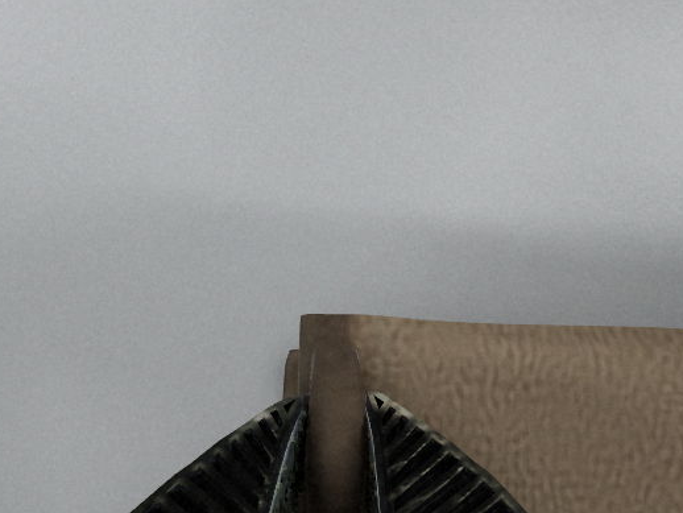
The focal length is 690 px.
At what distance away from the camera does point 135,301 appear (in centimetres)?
21.9

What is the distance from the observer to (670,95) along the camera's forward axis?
0.861ft

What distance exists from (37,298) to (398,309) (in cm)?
11.3

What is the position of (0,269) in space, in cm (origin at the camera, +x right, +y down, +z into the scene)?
(-10.5, 0.4, 21.7)

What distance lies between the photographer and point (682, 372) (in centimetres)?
15.2

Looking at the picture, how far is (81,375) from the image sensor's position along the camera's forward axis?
0.212 meters

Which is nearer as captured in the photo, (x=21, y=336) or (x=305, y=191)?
(x=21, y=336)

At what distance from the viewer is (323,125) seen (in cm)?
24.3

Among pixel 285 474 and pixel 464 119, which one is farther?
pixel 464 119

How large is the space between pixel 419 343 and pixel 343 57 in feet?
0.467

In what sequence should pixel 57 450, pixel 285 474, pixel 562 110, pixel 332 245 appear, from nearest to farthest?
1. pixel 285 474
2. pixel 57 450
3. pixel 332 245
4. pixel 562 110

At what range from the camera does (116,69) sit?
240 mm

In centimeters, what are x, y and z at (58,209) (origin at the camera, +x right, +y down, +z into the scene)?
(-9.0, -1.5, 22.4)

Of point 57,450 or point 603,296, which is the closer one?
point 57,450

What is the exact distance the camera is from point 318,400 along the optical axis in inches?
4.65

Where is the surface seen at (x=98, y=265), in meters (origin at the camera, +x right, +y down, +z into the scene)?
(-0.076, 0.003, 0.221)

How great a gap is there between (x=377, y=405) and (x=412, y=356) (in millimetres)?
20

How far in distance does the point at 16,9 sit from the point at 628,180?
224 millimetres

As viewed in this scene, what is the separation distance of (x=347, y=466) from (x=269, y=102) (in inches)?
6.24

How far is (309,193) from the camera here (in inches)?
9.26

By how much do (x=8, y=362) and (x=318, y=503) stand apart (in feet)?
0.442

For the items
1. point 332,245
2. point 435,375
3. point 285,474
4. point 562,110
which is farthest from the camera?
point 562,110

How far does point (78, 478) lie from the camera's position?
20.4cm
